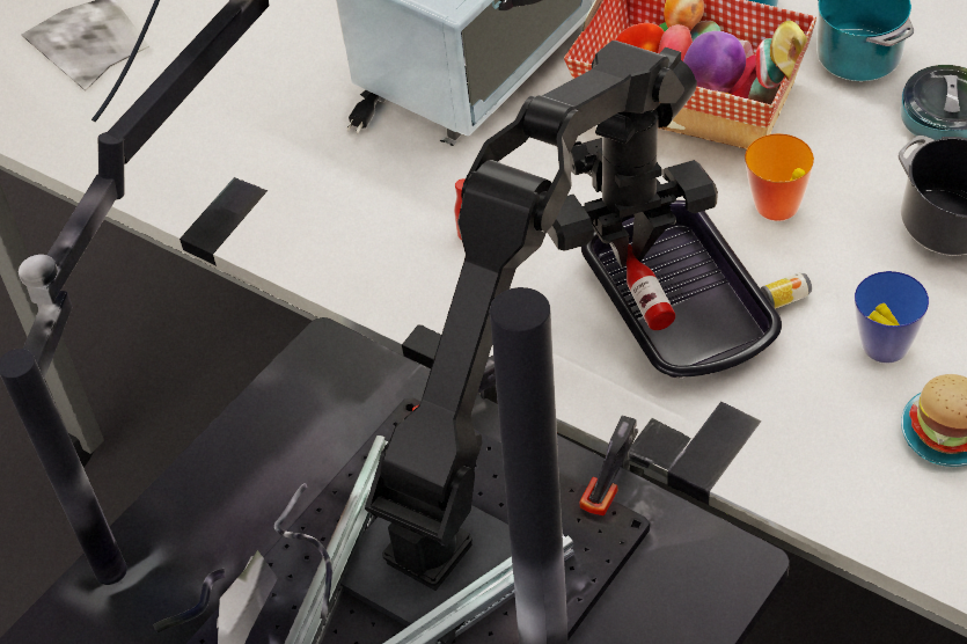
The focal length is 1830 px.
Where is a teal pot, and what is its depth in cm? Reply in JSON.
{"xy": [874, 16], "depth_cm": 231.3}
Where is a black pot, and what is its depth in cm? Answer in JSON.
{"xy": [943, 189], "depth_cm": 212.5}
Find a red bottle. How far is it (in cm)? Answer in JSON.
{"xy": [640, 279], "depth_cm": 197.1}
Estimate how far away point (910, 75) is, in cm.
227.0
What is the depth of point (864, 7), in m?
2.307
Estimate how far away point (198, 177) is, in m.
2.211
